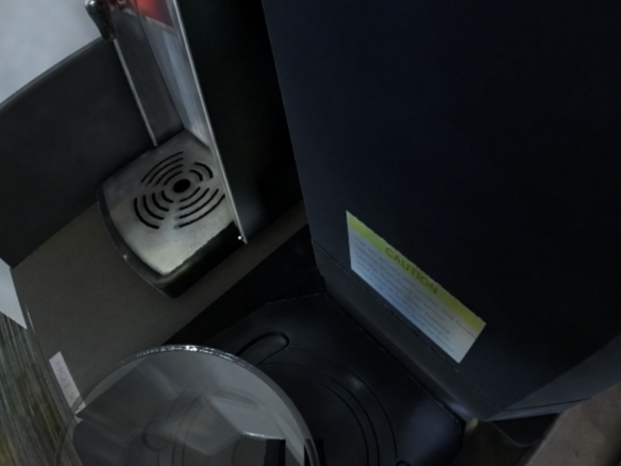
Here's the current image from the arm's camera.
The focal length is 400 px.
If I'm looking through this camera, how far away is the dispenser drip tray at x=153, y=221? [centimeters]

Maybe 33.5 cm.

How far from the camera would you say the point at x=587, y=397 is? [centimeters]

Depth: 15.8 cm.

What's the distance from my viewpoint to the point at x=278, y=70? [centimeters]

I'd say 14.3 cm.

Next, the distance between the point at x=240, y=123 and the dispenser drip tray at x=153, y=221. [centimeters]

About 13.9 cm, straight-line.

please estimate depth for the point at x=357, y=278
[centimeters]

Roughly 21.8 cm from the viewpoint.

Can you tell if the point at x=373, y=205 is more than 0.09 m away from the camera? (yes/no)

yes

